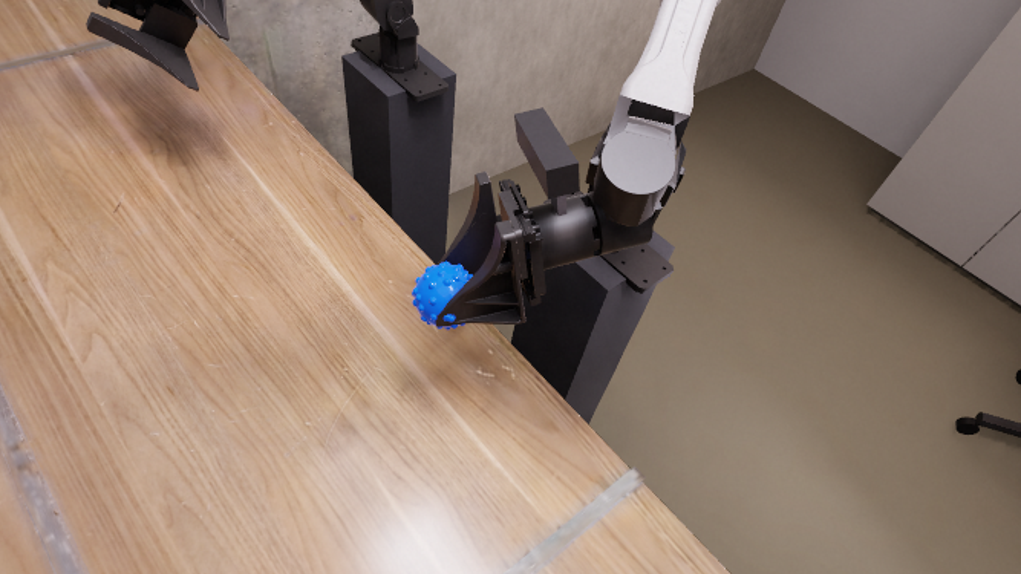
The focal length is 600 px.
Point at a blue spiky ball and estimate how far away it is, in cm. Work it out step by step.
Position in the image: (426, 290)
Opposite edges: (418, 312), (453, 265)
Span in the image = √((453 − 418)² + (312 − 265)²) = 59 px
Real span ≈ 5.3 cm
Distance = focal length × real span ÷ span in the image = 600 × 5.3 ÷ 59 = 53.9 cm
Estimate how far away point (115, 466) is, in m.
0.571
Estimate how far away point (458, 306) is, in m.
0.532
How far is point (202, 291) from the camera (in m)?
0.706
